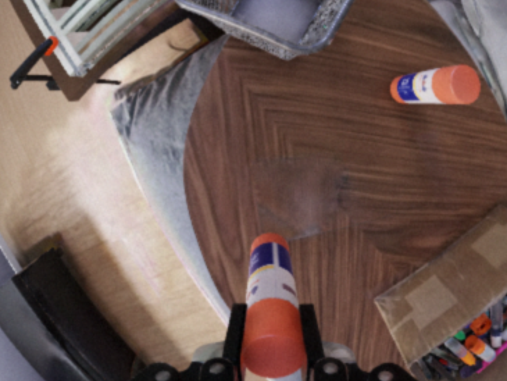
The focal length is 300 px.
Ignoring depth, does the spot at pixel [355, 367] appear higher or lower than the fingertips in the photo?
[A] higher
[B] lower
[B] lower
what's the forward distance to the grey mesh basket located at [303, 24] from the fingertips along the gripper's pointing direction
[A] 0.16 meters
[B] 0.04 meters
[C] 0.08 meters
[A] 0.16 meters
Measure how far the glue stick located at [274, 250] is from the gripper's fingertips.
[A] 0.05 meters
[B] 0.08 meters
[A] 0.05 meters
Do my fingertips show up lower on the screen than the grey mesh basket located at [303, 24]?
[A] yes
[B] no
[A] yes
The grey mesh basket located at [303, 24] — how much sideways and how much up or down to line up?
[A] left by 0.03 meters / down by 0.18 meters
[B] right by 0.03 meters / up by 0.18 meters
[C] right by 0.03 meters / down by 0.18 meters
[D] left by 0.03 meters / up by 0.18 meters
[B] right by 0.03 meters / up by 0.18 meters
